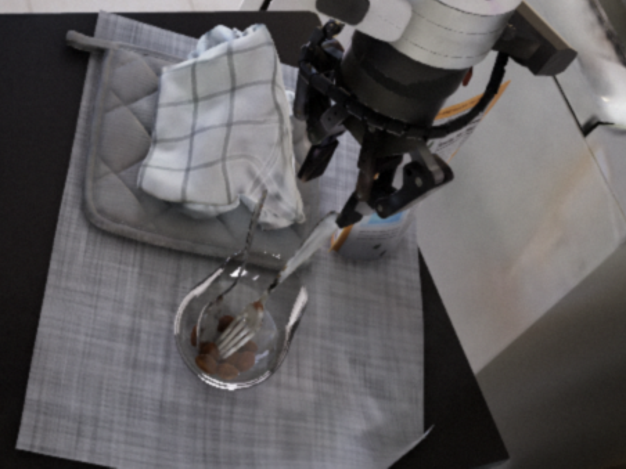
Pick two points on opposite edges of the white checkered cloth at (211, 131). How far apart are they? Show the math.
True size ≈ 12.4 cm
Opposite edges: (152, 138), (290, 122)
Size in pixels = √((290 - 152)² + (138 - 122)²) = 139 px
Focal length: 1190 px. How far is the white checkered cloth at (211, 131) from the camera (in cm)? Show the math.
Depth = focal length × true size / size in pixels = 1190 × 12.4 / 139 = 106.2 cm
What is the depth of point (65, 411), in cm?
88.6
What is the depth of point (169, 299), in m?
0.976
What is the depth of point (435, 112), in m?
0.764
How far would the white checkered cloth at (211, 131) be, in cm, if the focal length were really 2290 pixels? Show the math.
Depth = focal length × true size / size in pixels = 2290 × 12.4 / 139 = 204.3 cm
